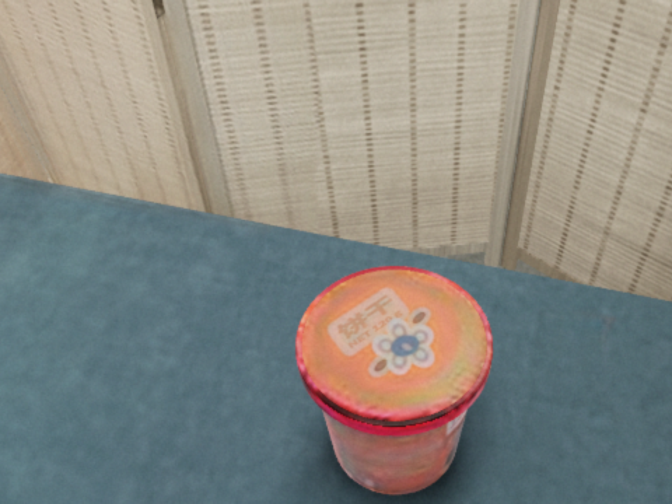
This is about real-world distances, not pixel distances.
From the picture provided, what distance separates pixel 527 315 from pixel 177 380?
27.7 cm

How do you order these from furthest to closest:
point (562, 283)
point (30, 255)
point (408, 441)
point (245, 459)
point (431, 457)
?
point (30, 255), point (562, 283), point (245, 459), point (431, 457), point (408, 441)

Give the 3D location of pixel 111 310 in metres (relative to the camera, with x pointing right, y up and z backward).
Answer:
(-0.185, -0.048, -0.591)

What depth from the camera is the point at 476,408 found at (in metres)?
0.503

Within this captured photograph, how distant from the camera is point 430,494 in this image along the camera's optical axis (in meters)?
0.462

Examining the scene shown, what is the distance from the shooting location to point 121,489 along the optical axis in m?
0.482

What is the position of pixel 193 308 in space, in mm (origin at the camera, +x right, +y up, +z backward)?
(-116, -47, -586)

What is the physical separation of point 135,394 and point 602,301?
37.3 cm

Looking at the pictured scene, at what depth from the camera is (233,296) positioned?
0.592m

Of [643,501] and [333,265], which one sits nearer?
[643,501]

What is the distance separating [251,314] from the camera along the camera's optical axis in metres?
0.577

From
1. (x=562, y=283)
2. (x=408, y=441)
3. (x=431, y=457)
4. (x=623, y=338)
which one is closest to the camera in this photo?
(x=408, y=441)

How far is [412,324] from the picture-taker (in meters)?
0.417

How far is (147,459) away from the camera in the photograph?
0.496 meters

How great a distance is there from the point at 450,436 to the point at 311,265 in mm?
231

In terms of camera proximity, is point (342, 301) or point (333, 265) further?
point (333, 265)

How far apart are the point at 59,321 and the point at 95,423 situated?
0.109 m

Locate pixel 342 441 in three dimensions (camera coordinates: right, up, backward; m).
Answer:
(0.004, -0.116, -0.432)

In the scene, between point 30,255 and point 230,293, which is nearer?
point 230,293

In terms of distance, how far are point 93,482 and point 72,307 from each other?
0.164 m

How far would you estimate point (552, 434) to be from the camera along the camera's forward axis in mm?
484

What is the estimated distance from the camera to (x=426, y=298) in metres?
0.429

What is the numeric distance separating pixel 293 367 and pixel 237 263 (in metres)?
0.122
